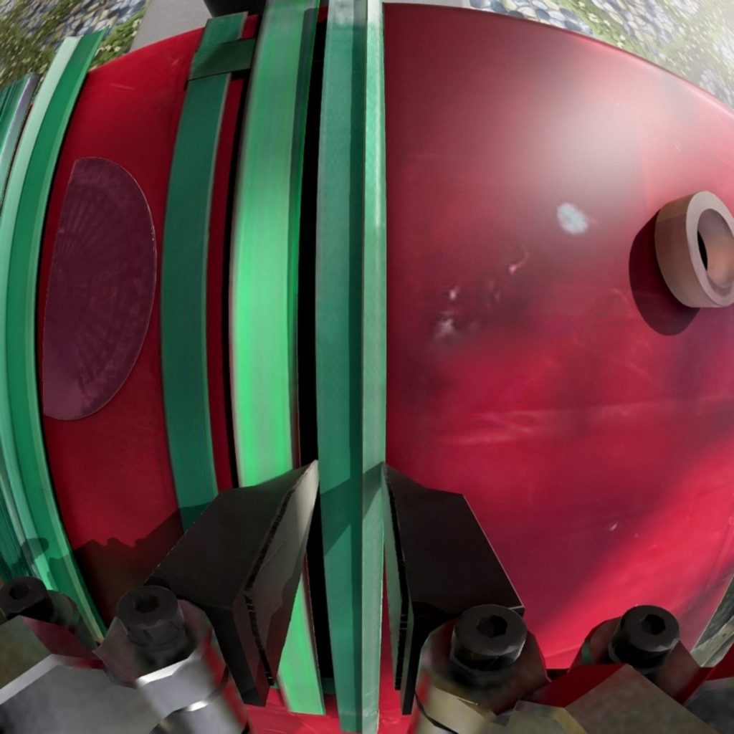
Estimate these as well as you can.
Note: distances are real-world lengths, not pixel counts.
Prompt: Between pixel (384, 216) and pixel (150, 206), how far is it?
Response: Just about 7.7 cm.

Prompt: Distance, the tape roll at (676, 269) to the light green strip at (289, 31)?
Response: Looks like 15.3 cm.

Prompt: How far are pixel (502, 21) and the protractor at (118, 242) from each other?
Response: Looks like 16.1 cm.

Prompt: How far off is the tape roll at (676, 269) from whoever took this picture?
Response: Somewhere near 8.7 cm.

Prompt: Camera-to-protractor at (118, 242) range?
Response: That's 9.3 cm.

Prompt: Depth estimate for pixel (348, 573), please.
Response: About 9.0 cm from the camera.

